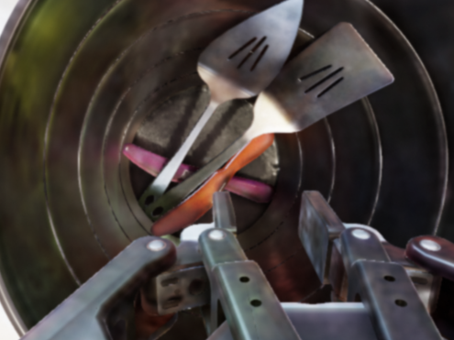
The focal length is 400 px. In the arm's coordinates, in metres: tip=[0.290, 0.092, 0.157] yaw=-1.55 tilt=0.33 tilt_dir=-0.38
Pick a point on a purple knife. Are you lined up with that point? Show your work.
Purple knife: at (255, 193)
Going straight down, the gripper lands at: (194, 179)
Offset right in the picture ≈ 0.073 m
Offset up in the picture ≈ -0.018 m
Picture right, in the arm's axes = (cos(yaw), sin(yaw)) = (cos(-1.55), sin(-1.55)) = (0.021, -1.000)
Picture up, in the arm's axes = (-sin(yaw), cos(yaw)) = (1.000, 0.021)
Move = offset right × picture right + offset up × picture up = 0.073 × (0.021, -1.000) + (-0.018) × (1.000, 0.021) = (-0.016, -0.073) m
New position = tip + move = (0.290, 0.092) + (-0.016, -0.073) = (0.274, 0.019) m
Distance to move = √((-0.016)² + (-0.073)²) = 0.075 m
Lined up (within 0.02 m)? 0.075 ≥ 0.02, so no
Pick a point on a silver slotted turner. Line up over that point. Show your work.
Silver slotted turner: at (283, 93)
Going straight down, the gripper lands at: (194, 179)
Offset right in the picture ≈ 0.067 m
Offset up in the picture ≈ 0.078 m
Picture right, in the arm's axes = (cos(yaw), sin(yaw)) = (cos(-1.55), sin(-1.55)) = (0.021, -1.000)
Picture up, in the arm's axes = (-sin(yaw), cos(yaw)) = (1.000, 0.021)
Move = offset right × picture right + offset up × picture up = 0.067 × (0.021, -1.000) + 0.078 × (1.000, 0.021) = (0.079, -0.065) m
New position = tip + move = (0.290, 0.092) + (0.079, -0.065) = (0.369, 0.027) m
Distance to move = √(0.079² + (-0.065)²) = 0.102 m
Already lined up (within 0.02 m)? 0.102 ≥ 0.02, so no
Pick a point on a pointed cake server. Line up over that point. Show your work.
Pointed cake server: at (226, 88)
Going straight down, the gripper lands at: (194, 179)
Offset right in the picture ≈ 0.020 m
Offset up in the picture ≈ 0.083 m
Picture right, in the arm's axes = (cos(yaw), sin(yaw)) = (cos(-1.55), sin(-1.55)) = (0.021, -1.000)
Picture up, in the arm's axes = (-sin(yaw), cos(yaw)) = (1.000, 0.021)
Move = offset right × picture right + offset up × picture up = 0.020 × (0.021, -1.000) + 0.083 × (1.000, 0.021) = (0.083, -0.018) m
New position = tip + move = (0.290, 0.092) + (0.083, -0.018) = (0.373, 0.074) m
Distance to move = √(0.083² + (-0.018)²) = 0.085 m
Already lined up (within 0.02 m)? 0.085 ≥ 0.02, so no
